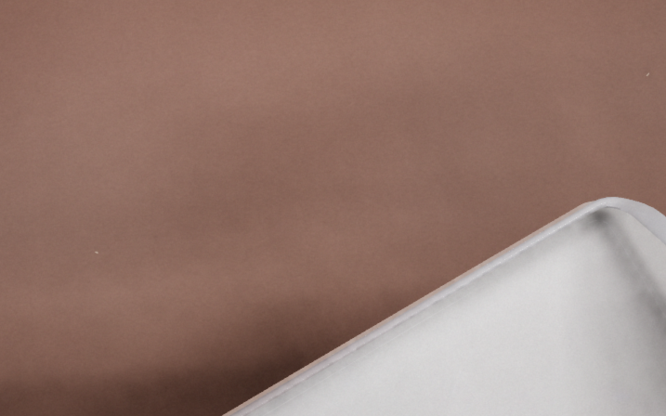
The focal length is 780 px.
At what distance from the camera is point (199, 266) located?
0.356 metres

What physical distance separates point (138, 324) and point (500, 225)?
17.0cm

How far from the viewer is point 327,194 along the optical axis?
0.355 metres

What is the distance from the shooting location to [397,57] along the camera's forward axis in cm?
35.7

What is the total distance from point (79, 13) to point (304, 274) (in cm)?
16.2

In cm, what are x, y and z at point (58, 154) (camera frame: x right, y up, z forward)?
(-12.8, 2.5, 36.2)

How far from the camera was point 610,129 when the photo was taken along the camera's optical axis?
35.1 cm

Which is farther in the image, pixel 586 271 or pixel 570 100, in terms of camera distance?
pixel 570 100

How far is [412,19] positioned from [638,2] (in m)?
0.102

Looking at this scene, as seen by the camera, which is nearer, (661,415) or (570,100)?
(661,415)

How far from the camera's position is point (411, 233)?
1.155 ft

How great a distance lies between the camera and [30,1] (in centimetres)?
36.7

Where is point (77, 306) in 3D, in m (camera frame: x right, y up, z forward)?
(-0.117, -0.045, 0.357)

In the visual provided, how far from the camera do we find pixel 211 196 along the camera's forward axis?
357 millimetres

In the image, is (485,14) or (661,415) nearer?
(661,415)

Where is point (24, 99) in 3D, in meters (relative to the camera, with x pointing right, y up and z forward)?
(-0.145, 0.051, 0.364)

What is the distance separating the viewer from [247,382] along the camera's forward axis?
1.154ft

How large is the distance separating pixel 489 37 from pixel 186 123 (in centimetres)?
14.5

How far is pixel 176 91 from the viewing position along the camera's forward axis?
0.361 m

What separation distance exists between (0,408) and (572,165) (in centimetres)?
28.3

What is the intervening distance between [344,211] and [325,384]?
163 mm
